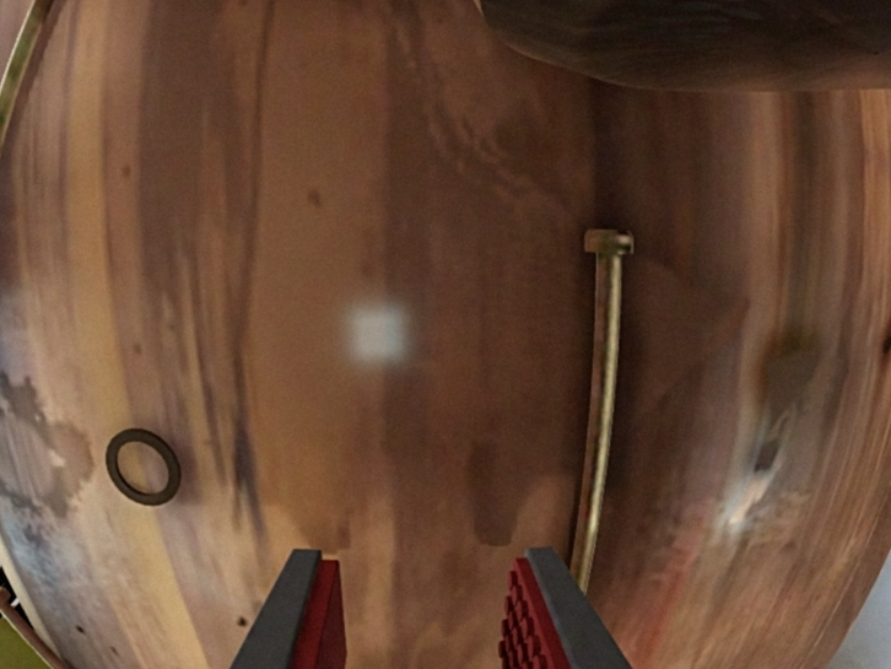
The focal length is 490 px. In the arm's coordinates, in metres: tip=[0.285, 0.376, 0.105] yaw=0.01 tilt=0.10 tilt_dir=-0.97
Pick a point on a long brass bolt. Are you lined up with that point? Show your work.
Long brass bolt: at (606, 379)
Spot straight below the gripper: (411, 525)
Gap right in the image ≈ 0.035 m
Gap up in the image ≈ 0.034 m
Image right, in the arm's axes = (cos(yaw), sin(yaw)) = (cos(0.01), sin(0.01)) = (1.000, 0.010)
Image up, in the arm's axes = (-sin(yaw), cos(yaw)) = (-0.010, 1.000)
Move = gap right × image right + gap up × image up = 0.035 × (1.000, 0.010) + 0.034 × (-0.010, 1.000) = (0.035, 0.034) m
New position = tip + move = (0.285, 0.376) + (0.035, 0.034) = (0.320, 0.410) m
Length of the move = √(0.035² + 0.034²) = 0.049 m
Lined up (within 0.02 m)? 0.049 ≥ 0.02, so no
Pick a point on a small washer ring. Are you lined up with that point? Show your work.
Small washer ring: at (172, 479)
Spot straight below the gripper: (411, 525)
Gap right in the image ≈ -0.050 m
Gap up in the image ≈ 0.012 m
Image right, in the arm's axes = (cos(yaw), sin(yaw)) = (cos(0.01), sin(0.01)) = (1.000, 0.010)
Image up, in the arm's axes = (-sin(yaw), cos(yaw)) = (-0.010, 1.000)
Move = gap right × image right + gap up × image up = -0.050 × (1.000, 0.010) + 0.012 × (-0.010, 1.000) = (-0.050, 0.011) m
New position = tip + move = (0.285, 0.376) + (-0.050, 0.011) = (0.235, 0.387) m
Length of the move = √((-0.050)² + 0.011²) = 0.051 m
Lined up (within 0.02 m)? 0.051 ≥ 0.02, so no
